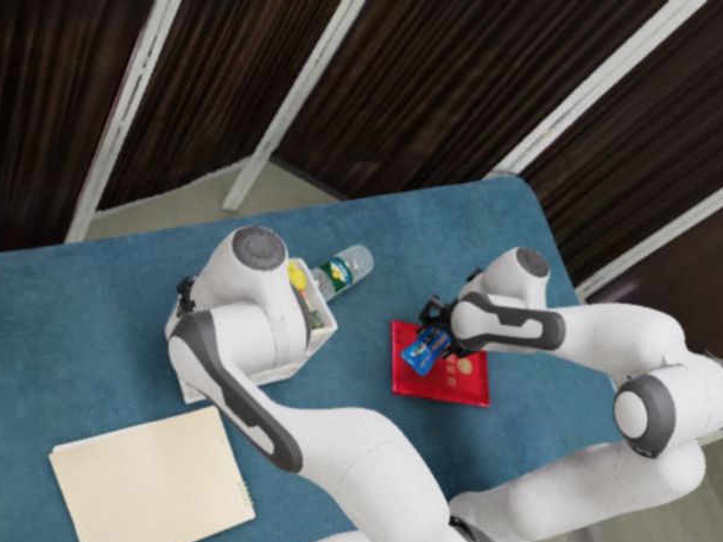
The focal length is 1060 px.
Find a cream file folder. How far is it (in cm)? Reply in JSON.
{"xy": [108, 479], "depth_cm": 177.1}
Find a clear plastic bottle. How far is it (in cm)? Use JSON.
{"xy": [353, 269], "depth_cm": 207.2}
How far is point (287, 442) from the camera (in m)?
1.215
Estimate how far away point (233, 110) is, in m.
2.340
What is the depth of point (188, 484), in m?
1.831
